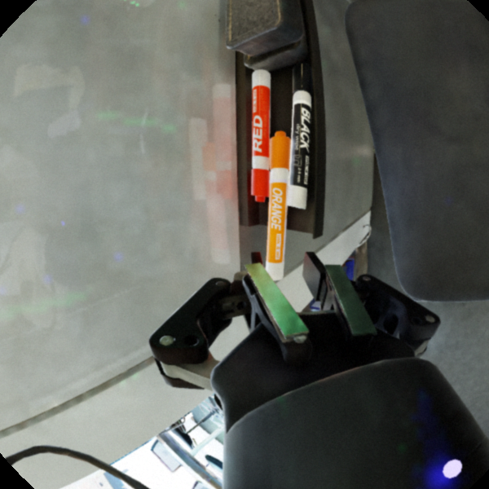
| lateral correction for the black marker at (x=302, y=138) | right |
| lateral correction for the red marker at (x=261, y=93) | left |
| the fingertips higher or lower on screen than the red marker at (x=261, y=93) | lower |
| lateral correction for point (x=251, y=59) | left |
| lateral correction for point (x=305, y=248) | right |
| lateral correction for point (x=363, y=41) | right |
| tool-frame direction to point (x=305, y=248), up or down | down |
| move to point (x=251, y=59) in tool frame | left by 0.023m, up by 0.167m, forward by 0.030m |
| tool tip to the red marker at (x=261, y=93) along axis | 0.039m |
